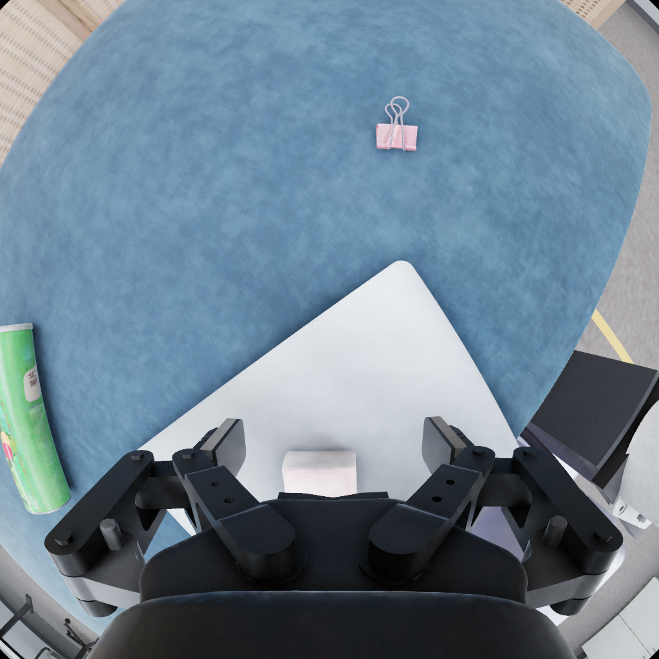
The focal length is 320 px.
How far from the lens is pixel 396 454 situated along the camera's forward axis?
22.6cm

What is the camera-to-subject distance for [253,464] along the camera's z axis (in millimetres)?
231

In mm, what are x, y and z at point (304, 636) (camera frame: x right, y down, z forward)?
(-2, 25, 17)

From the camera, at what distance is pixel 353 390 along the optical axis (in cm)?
22.3

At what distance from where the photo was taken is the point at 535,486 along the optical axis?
7.1cm

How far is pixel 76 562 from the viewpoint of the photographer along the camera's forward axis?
0.040m

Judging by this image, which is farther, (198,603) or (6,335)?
(6,335)

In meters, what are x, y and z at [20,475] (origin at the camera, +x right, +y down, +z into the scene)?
(-0.325, 0.153, 0.192)

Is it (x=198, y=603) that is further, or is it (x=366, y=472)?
(x=366, y=472)

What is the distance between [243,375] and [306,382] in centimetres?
4.7

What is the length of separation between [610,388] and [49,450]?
0.672m

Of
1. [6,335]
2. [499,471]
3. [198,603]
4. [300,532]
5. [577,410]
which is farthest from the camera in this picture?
[577,410]

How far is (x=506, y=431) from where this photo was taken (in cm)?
22.4

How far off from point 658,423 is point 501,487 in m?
0.316

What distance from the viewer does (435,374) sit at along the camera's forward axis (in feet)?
0.723

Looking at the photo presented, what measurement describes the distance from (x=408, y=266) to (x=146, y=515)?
0.687 ft

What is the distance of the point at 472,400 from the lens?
222 millimetres

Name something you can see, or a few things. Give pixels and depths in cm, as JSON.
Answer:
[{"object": "pink binder clip", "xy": [383, 134], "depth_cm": 21.1}, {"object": "green chips can", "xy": [23, 408], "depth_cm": 20.6}]
